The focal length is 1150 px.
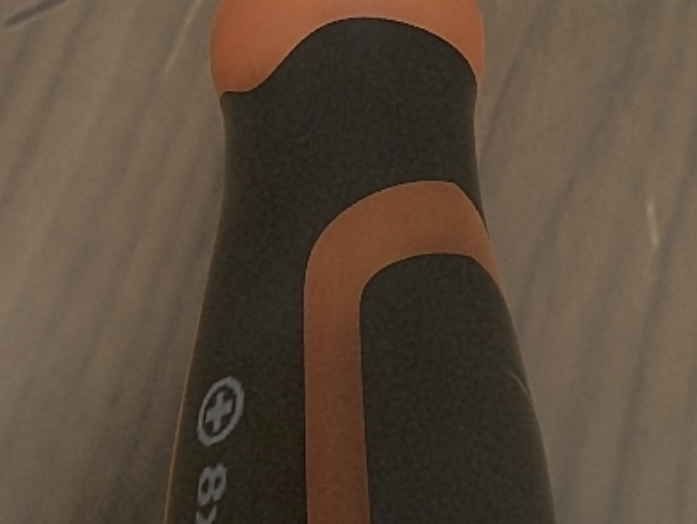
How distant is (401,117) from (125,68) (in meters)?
0.092

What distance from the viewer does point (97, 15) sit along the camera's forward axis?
200mm

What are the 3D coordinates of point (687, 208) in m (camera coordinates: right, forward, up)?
(0.054, 0.182, 0.009)

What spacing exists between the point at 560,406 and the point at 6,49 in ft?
0.363

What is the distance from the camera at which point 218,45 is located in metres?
0.129

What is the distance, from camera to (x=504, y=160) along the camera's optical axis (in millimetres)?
187

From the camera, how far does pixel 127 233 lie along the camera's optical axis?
181mm

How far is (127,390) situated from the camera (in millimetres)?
170

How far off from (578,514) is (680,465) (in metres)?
0.017

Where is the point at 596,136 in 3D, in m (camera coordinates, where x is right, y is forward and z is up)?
(0.041, 0.188, 0.021)

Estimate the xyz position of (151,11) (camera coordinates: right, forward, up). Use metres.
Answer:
(-0.035, 0.200, 0.044)

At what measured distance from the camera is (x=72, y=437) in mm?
167

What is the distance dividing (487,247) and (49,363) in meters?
0.083

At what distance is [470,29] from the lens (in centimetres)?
12.8

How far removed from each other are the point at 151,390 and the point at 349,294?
0.076 metres

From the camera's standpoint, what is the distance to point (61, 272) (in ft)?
0.585

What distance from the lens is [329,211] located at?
0.108 m
